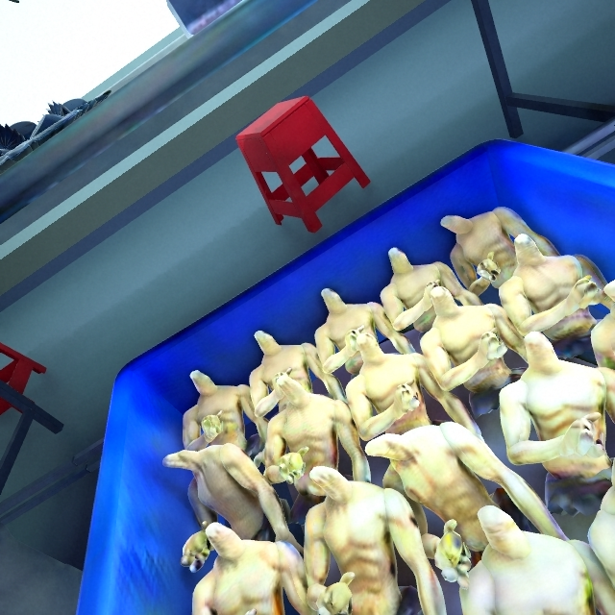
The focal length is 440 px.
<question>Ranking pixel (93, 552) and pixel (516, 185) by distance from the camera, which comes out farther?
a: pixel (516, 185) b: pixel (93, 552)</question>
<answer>a</answer>
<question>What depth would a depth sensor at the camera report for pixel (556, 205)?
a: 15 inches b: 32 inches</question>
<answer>a</answer>
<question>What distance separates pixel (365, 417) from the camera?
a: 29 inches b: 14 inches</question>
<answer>b</answer>
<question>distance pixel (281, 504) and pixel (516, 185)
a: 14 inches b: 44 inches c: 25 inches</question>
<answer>a</answer>
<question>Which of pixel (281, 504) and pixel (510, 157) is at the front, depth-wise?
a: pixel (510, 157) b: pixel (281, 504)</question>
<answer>b</answer>
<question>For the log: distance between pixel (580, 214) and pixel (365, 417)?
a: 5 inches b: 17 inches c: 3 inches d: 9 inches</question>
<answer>d</answer>
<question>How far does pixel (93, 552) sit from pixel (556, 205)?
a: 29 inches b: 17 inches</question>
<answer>b</answer>
